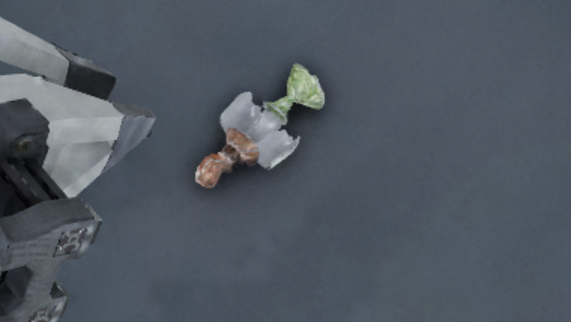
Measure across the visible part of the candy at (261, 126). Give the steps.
Physical size ≈ 7.5 cm
Edges: (202, 186), (313, 75)
Size in the image = √((313 − 202)² + (186 − 75)²) = 157 px
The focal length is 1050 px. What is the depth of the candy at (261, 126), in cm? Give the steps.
Distance from the camera = focal length × physical size / size in the image = 1050 × 7.5 / 157 = 50.2 cm
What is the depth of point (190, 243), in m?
0.458
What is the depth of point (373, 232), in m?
0.463
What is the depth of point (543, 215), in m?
0.469
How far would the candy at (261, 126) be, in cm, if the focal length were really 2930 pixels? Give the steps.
Distance from the camera = focal length × physical size / size in the image = 2930 × 7.5 / 157 = 140.0 cm
